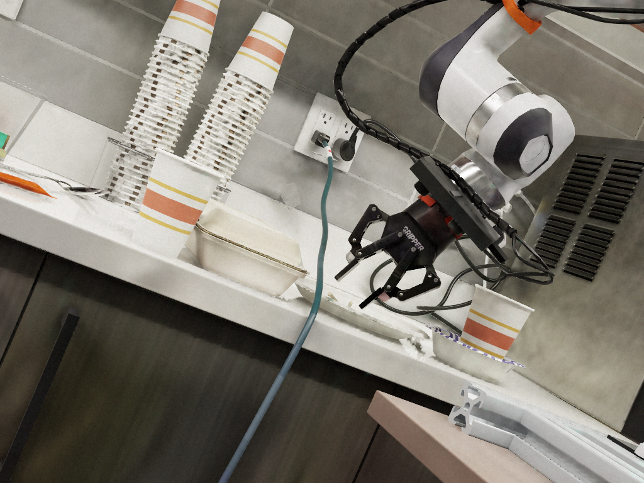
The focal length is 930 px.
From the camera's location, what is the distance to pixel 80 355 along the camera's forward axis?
1063 millimetres

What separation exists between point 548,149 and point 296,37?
691mm

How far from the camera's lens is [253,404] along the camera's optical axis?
113.4 centimetres

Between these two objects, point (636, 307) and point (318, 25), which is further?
point (318, 25)

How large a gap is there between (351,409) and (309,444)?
0.069 metres

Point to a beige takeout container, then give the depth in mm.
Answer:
[261,259], 1127 mm

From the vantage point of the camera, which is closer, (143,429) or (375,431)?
(143,429)

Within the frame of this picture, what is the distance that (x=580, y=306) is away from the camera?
5.040 feet

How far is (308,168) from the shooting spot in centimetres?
171.8

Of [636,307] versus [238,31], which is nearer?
[636,307]

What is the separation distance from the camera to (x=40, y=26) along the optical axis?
154.3 cm

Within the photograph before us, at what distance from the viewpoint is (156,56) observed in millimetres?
1501

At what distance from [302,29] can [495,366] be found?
2.439ft

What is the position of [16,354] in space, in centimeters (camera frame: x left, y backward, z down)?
(34.3, -104.1, 12.7)

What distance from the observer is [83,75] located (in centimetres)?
157.5

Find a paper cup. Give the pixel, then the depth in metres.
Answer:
[191,183], 1.082 metres

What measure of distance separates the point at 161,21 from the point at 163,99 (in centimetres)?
18.5

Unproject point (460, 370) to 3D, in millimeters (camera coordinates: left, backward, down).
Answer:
(-187, -1255, 175)

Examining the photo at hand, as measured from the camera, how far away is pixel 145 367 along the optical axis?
42.81 inches
